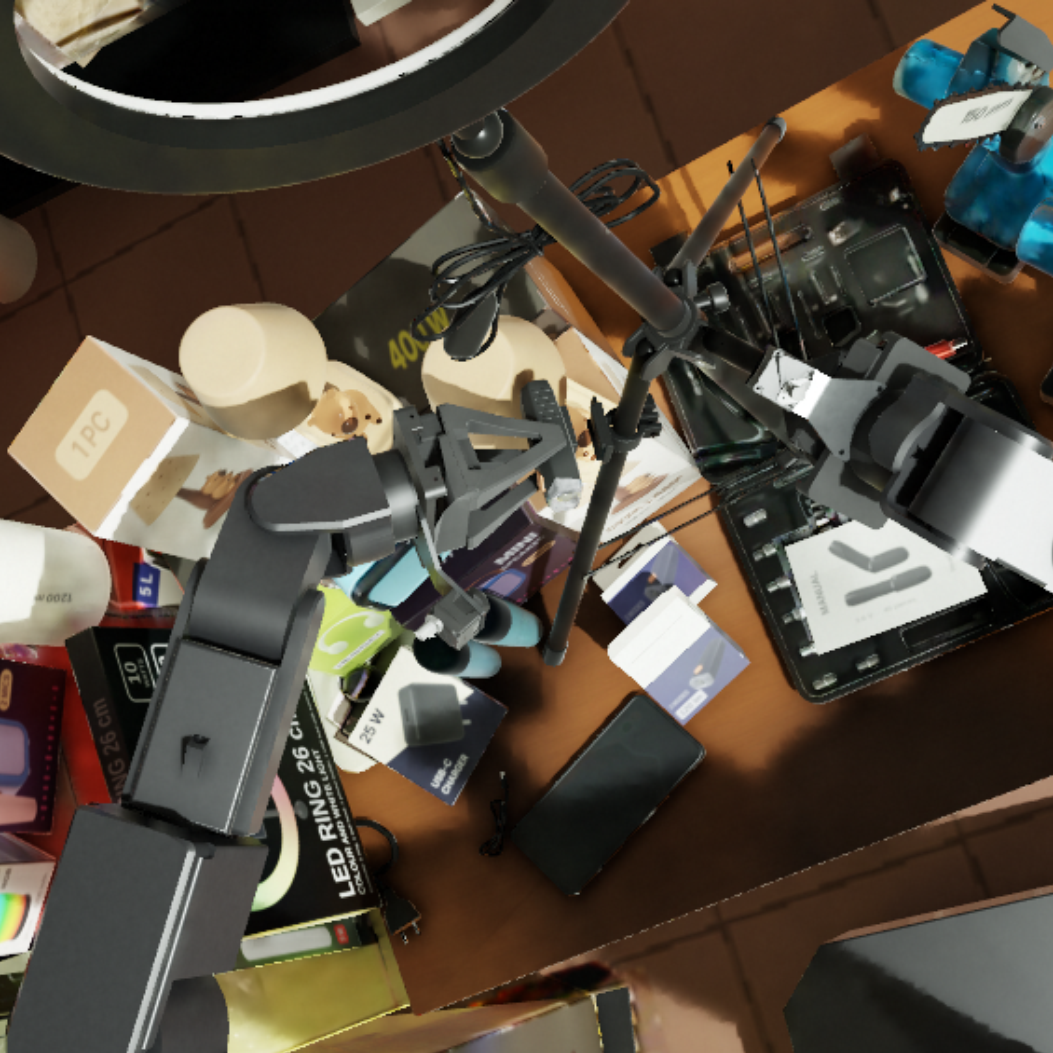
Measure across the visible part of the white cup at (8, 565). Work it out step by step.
True size ≈ 9.5 cm
Edges: (8, 520), (8, 642)
Apparent size = 642 - 520 = 122 px
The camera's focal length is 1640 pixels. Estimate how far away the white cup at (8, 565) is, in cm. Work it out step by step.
Depth = focal length * true size / apparent size = 1640 * 9.5 / 122 = 127.7 cm
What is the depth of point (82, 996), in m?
0.901
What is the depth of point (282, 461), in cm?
123.6
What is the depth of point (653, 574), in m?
1.339
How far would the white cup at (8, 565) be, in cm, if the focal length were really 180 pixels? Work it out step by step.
Depth = focal length * true size / apparent size = 180 * 9.5 / 122 = 14.0 cm
